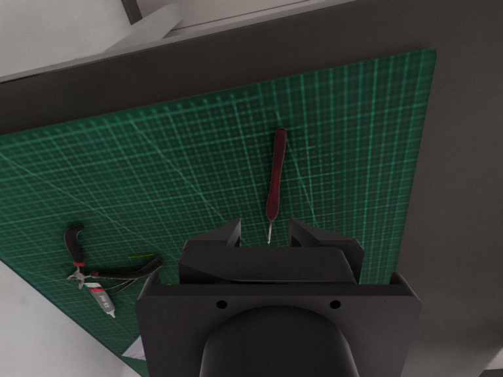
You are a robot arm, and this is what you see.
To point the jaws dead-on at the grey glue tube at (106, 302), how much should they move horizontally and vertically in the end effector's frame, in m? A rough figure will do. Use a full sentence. To line the gripper up with the grey glue tube at (106, 302) in its own frame, it should move 0.20 m left and 0.18 m down.
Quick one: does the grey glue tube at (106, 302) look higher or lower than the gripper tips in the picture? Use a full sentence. The grey glue tube at (106, 302) is lower in the picture.
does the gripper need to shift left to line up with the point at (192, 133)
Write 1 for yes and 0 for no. 1
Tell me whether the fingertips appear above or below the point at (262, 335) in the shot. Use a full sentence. The fingertips appear above the point at (262, 335) in the shot.
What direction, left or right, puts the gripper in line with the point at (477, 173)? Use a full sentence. With the gripper as reference, the point at (477, 173) sits to the right.
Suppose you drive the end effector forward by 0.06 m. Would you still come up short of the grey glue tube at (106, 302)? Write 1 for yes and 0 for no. 1
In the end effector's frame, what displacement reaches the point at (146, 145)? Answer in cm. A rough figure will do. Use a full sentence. The TCP reaches the point at (146, 145) after a tool-frame translation of 10 cm left, 4 cm up and 5 cm forward.
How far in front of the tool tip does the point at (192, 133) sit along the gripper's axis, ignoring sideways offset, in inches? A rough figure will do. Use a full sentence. Looking down the gripper's axis, the fingertips are behind the point at (192, 133) by 2 in.
